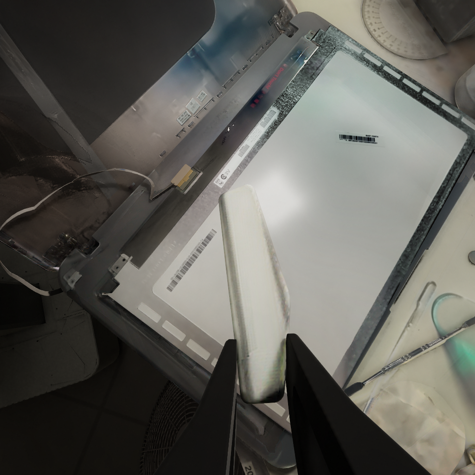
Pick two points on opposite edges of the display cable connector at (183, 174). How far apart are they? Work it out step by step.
Physical size ≈ 2.3 cm
Edges: (174, 185), (190, 167)
Apparent size = sqrt((190 - 174)^2 + (185 - 167)^2) = 24 px
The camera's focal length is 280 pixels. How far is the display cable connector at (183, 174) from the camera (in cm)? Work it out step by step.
Depth = focal length * physical size / apparent size = 280 * 2.3 / 24 = 26.8 cm
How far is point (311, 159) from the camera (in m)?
0.27
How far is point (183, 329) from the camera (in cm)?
22.7
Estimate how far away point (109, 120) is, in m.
0.25
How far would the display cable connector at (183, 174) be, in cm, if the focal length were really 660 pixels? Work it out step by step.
Depth = focal length * physical size / apparent size = 660 * 2.3 / 24 = 63.2 cm
